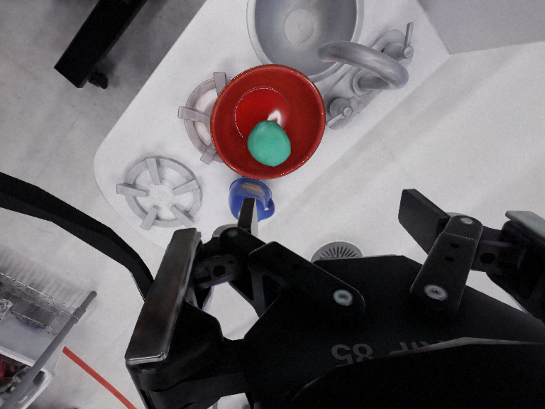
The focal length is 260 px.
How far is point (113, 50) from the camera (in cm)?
74.6
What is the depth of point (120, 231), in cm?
99.3
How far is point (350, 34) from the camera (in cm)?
38.7
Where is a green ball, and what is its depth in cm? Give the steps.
Position in the image: (260, 139)
Endpoints: (253, 127), (285, 160)
Size in the image = sqrt((285 - 253)^2 + (160 - 127)^2) = 46 px
Physical size: about 6.5 cm
Distance = focal length * physical size / size in the image = 260 * 6.5 / 46 = 36.7 cm
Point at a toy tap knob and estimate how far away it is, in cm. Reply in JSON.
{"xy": [407, 52], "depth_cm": 33.4}
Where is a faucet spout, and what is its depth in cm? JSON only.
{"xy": [385, 64], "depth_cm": 25.1}
